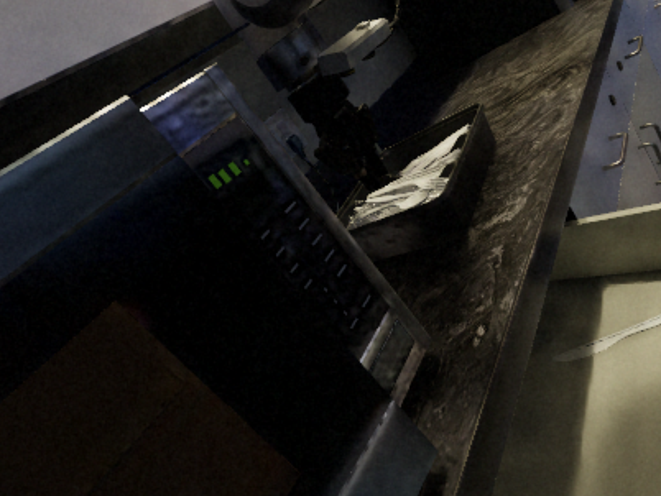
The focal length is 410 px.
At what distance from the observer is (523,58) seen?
1.021 m

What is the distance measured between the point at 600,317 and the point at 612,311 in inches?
0.63

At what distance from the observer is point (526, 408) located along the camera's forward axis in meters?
0.520

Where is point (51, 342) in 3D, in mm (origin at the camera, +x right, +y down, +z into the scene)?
(-125, 42, 191)

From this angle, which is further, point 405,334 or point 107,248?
point 405,334

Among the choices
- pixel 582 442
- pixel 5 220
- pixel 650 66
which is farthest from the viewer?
pixel 650 66

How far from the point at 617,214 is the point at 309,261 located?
1.395 feet

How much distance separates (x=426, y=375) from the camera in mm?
420

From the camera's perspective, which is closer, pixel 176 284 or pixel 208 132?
pixel 176 284

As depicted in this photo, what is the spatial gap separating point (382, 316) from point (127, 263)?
0.236 m

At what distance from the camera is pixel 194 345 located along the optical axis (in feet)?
0.743

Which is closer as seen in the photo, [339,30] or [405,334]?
[405,334]

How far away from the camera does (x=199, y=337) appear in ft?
0.749

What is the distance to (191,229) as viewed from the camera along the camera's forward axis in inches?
9.02

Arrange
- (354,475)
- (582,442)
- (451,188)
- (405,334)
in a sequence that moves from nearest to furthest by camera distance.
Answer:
(354,475) < (405,334) < (582,442) < (451,188)

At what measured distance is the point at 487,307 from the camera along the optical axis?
1.432 feet

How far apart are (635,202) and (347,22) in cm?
94.3

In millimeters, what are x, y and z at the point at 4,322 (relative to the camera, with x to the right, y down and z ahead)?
(-140, 31, 181)

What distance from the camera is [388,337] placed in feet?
1.260

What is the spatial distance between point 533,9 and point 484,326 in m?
1.152

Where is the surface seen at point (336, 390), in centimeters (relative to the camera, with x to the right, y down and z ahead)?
(0.4, 9.1, 27.6)

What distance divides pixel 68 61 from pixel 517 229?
1.815ft

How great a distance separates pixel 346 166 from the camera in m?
0.540
